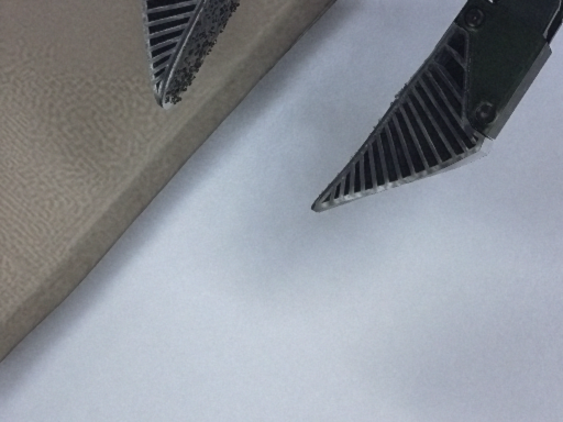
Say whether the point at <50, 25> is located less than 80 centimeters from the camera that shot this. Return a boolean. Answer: true
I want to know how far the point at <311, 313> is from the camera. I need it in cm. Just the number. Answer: 35.7
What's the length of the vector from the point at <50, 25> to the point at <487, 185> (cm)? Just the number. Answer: 16.8
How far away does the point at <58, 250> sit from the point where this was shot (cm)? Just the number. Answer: 35.9
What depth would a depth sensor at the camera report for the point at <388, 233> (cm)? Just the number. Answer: 36.7
